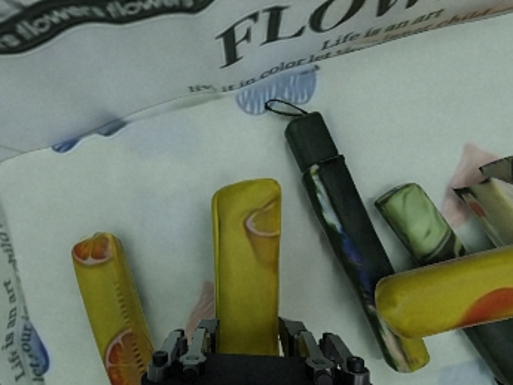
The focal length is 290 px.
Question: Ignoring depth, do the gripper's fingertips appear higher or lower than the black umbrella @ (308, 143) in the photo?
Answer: lower

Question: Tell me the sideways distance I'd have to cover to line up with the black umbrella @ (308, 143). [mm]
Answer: 55mm to the right

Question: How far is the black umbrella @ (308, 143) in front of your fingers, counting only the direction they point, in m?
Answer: 0.044m

